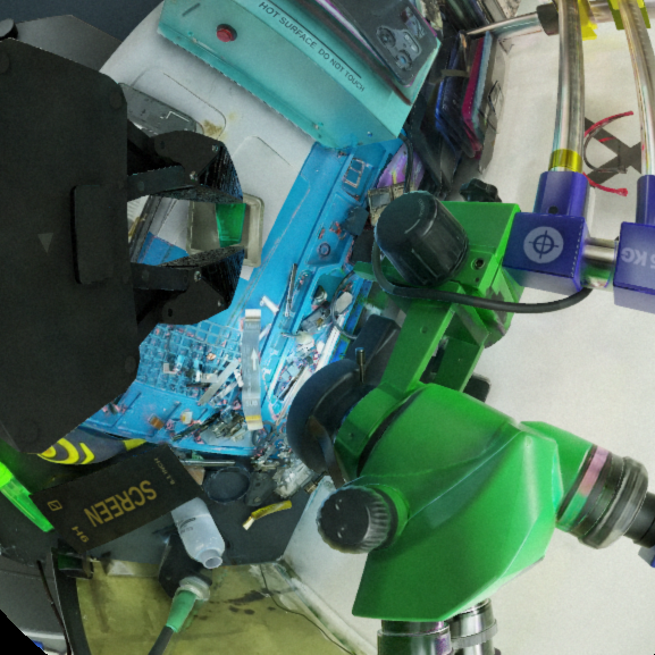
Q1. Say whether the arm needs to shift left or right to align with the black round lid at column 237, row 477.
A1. Left.

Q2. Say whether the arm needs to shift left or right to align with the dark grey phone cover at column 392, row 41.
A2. Right.

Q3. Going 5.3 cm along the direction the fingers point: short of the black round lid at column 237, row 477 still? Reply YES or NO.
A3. NO.

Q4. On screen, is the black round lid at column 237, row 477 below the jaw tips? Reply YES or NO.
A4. YES.

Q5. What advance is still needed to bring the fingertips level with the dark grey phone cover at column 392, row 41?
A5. 27 mm.

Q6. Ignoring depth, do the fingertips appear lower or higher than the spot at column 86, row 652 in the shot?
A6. Higher.

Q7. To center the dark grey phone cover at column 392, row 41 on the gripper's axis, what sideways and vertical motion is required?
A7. Right by 99 mm and up by 135 mm.

